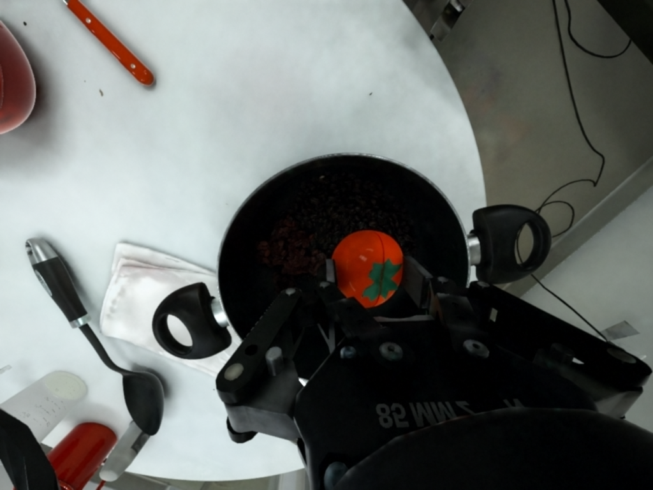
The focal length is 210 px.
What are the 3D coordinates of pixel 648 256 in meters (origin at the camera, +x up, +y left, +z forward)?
(-0.043, -1.255, 0.822)

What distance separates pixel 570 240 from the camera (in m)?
1.067

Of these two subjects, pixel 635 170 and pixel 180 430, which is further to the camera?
pixel 635 170

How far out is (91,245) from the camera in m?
0.290

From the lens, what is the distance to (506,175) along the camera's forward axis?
99.9cm

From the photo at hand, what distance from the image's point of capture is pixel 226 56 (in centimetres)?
23.2

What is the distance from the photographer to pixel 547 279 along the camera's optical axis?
104.6 cm

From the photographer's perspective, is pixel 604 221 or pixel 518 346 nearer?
pixel 518 346

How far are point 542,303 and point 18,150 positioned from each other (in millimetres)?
1633

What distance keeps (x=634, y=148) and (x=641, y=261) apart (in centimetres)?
57.3

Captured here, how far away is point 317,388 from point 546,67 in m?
1.445

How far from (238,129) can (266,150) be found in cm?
3.9

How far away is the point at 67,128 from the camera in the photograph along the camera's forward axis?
247mm

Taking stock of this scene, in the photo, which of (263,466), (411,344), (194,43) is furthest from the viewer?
(263,466)

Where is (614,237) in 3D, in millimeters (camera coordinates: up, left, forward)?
(33, -1280, 939)

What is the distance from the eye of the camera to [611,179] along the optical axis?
1.024m

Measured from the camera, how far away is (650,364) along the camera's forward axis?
677mm

